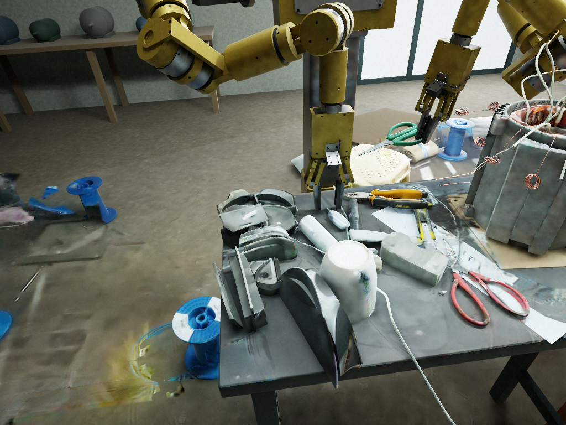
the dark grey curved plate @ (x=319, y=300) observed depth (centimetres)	51
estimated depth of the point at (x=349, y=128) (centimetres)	68
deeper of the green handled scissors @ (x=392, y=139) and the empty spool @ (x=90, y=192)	empty spool
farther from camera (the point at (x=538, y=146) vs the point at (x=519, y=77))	point at (x=519, y=77)
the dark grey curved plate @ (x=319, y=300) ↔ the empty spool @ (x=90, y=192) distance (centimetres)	219
